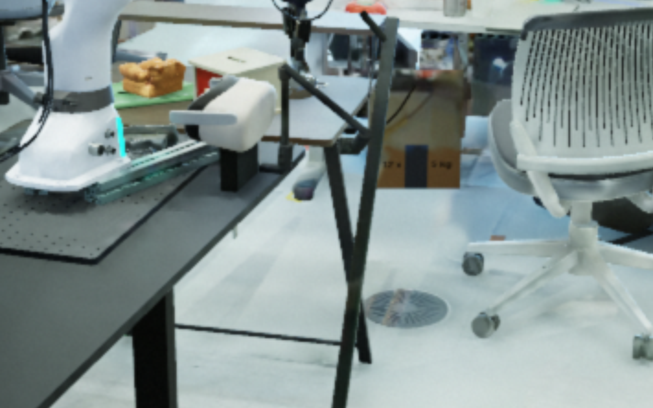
Q1. Estimate the camera's range to the spot at pixel (560, 256).
A1. ~346cm

Q2. Could you check if the spot at pixel (490, 282) is closer to the camera than 200cm?
A2. No

Q3. what is distance of the light office chair at (591, 90) to the camera
A3. ~316cm

Q4. Camera-to-spot at pixel (284, 324) range?
A4. ~346cm

Q5. From this vantage point, how far off is the spot at pixel (133, 254)?
A5. ~209cm

